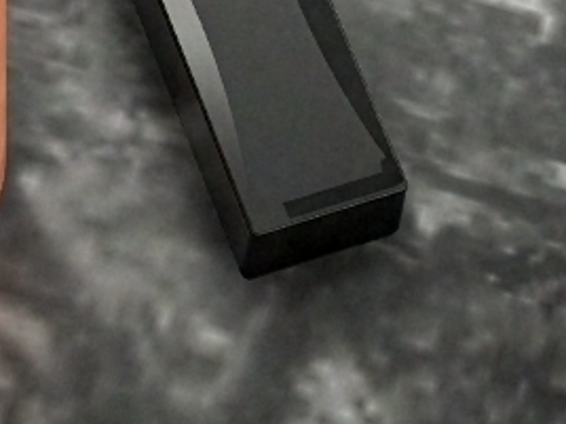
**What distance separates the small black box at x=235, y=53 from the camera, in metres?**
approximately 0.700 m

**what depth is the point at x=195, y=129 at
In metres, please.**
approximately 0.705 m

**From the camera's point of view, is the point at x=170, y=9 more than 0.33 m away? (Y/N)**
Y

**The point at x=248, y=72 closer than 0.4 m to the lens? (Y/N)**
N

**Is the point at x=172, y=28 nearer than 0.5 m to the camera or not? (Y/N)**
N

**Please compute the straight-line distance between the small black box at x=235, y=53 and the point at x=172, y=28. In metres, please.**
approximately 0.018 m

